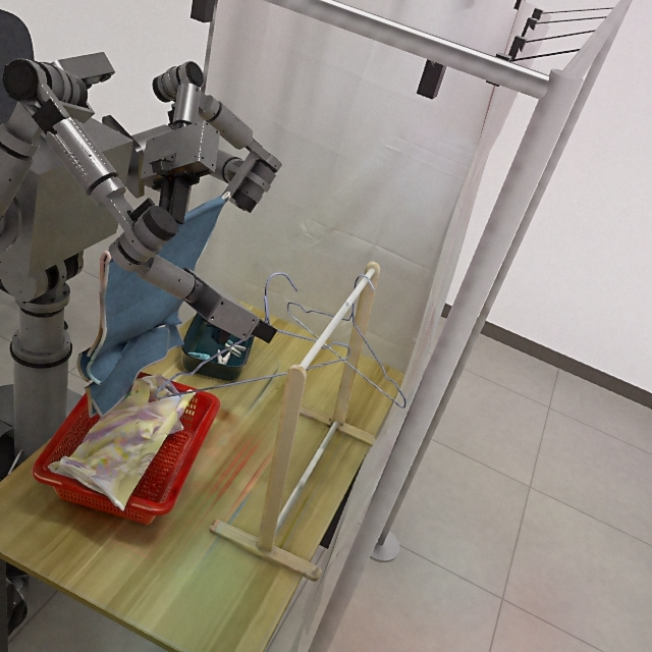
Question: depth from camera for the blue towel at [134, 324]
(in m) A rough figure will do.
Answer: Roughly 1.2 metres

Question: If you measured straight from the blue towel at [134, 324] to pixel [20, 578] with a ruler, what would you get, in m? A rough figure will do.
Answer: Roughly 1.0 metres

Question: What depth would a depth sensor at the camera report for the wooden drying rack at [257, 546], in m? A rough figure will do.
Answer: Roughly 1.3 metres

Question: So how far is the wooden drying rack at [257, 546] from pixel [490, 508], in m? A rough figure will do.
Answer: Roughly 1.5 metres

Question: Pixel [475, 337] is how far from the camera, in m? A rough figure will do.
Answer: Roughly 1.9 metres

